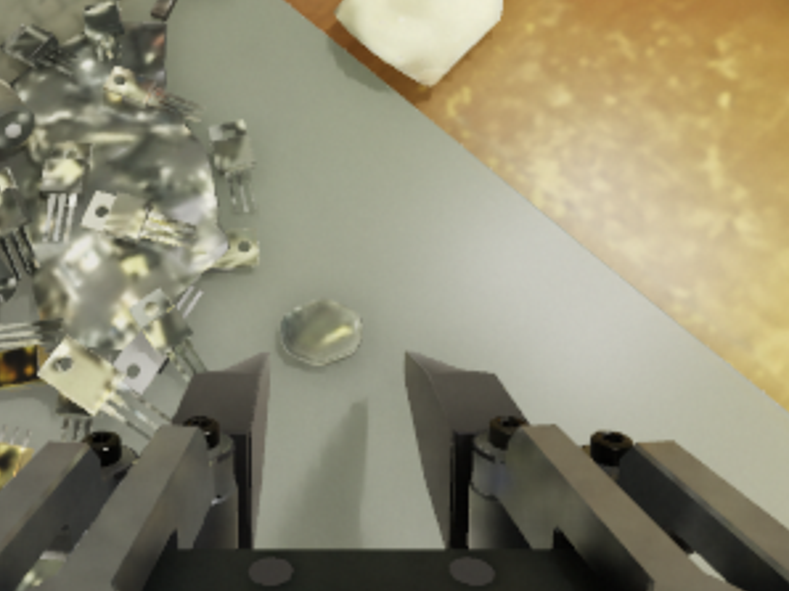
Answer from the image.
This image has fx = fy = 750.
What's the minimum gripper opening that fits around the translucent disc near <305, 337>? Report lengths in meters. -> Approximately 0.020 meters.
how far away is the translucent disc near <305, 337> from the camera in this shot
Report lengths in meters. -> Close to 0.187 meters.
